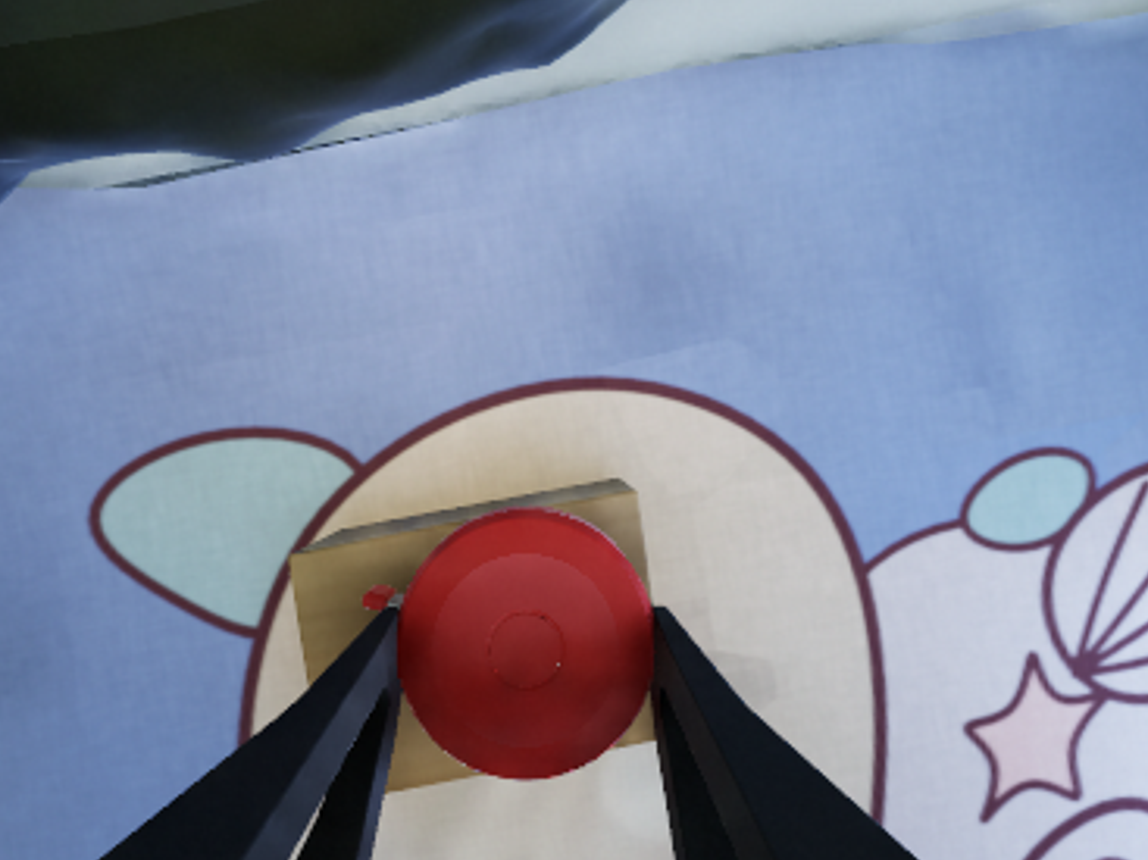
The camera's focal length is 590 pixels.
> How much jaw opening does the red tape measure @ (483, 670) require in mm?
51
